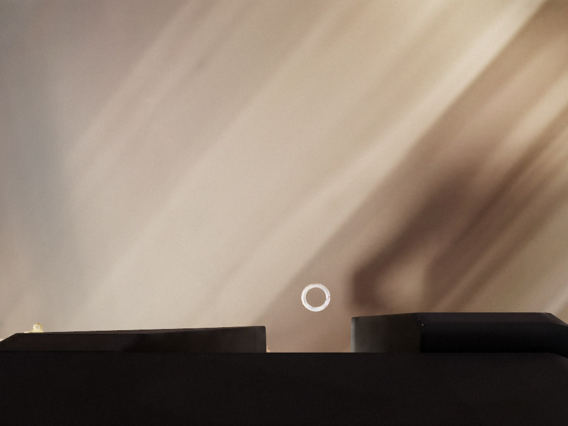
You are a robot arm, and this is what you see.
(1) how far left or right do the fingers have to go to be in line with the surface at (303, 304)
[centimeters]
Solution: 0.4 cm left.
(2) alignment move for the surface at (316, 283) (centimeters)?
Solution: 0.1 cm right; 0.8 cm up.
